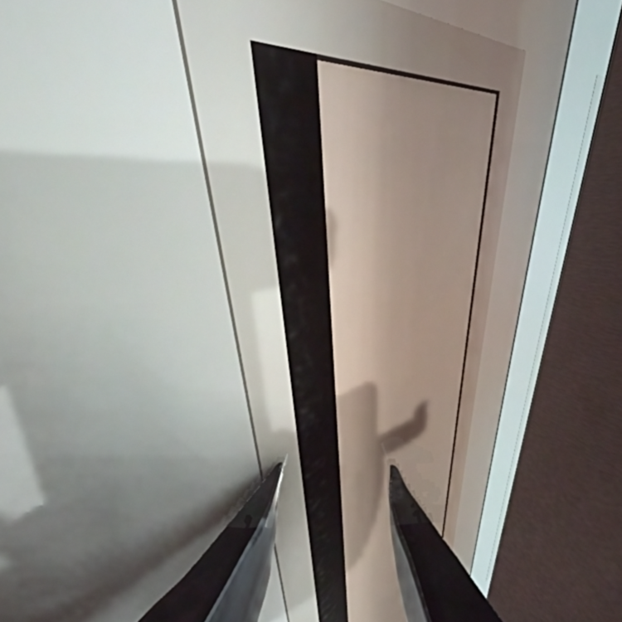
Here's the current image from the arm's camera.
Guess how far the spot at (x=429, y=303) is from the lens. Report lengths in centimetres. 12.9 cm.
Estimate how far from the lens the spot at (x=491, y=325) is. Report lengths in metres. The depth is 0.159 m.
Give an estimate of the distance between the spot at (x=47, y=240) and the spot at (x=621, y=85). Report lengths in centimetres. That's roughly 17.8 cm.
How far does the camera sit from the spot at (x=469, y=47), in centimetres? 10.2 cm or so.
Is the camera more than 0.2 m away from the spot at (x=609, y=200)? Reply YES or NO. NO
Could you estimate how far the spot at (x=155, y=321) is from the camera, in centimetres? The spot at (x=155, y=321) sits about 7.9 cm away.
